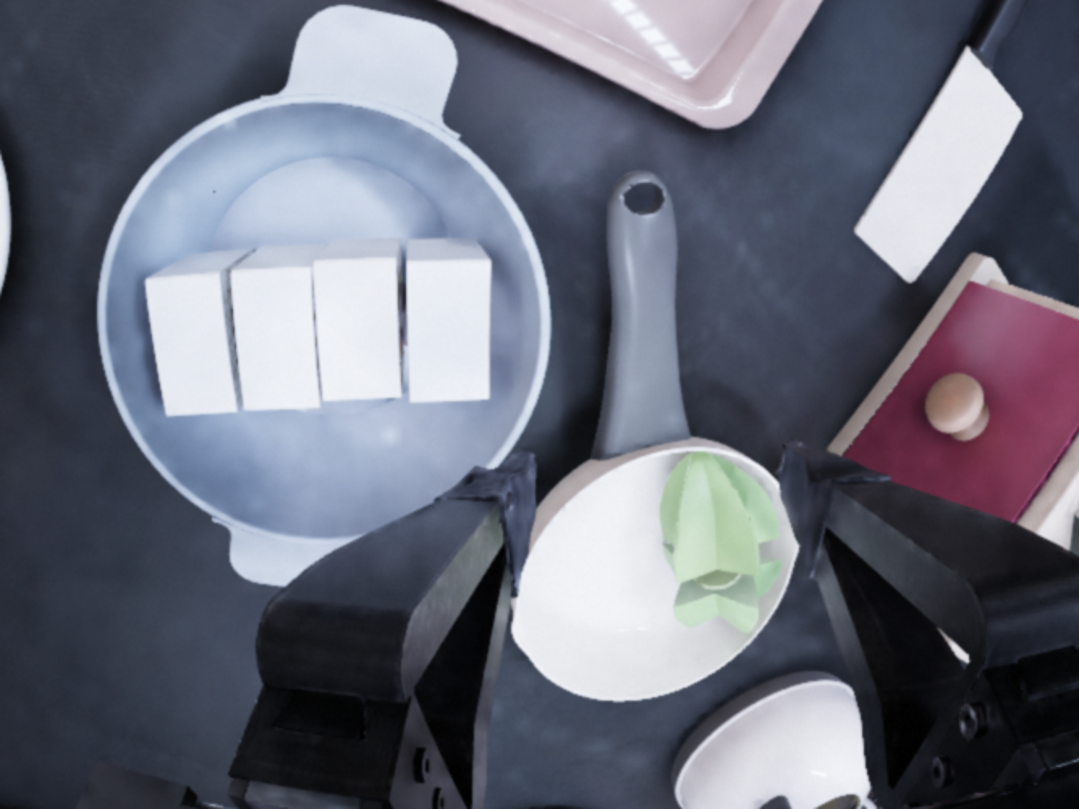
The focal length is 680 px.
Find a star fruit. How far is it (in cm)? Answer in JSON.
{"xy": [728, 516], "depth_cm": 24.0}
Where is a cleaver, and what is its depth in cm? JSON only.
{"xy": [926, 178], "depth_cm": 25.8}
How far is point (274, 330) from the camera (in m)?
0.15
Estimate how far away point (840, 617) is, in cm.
11.6
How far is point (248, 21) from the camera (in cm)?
16.3
